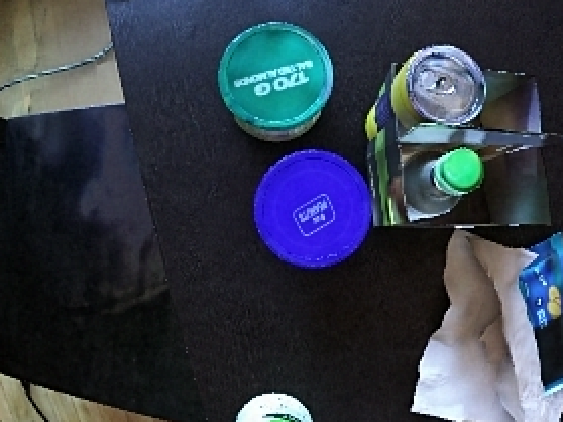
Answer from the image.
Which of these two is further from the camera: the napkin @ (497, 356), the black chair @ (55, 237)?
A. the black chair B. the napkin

A

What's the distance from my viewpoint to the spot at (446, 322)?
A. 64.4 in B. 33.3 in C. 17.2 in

C

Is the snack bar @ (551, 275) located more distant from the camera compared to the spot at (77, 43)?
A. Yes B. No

B

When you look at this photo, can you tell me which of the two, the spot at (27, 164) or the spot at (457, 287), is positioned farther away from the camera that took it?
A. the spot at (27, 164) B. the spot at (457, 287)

A

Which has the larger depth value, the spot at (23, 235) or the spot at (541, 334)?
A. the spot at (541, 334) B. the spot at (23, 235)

B

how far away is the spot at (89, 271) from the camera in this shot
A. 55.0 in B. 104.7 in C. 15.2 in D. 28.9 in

D

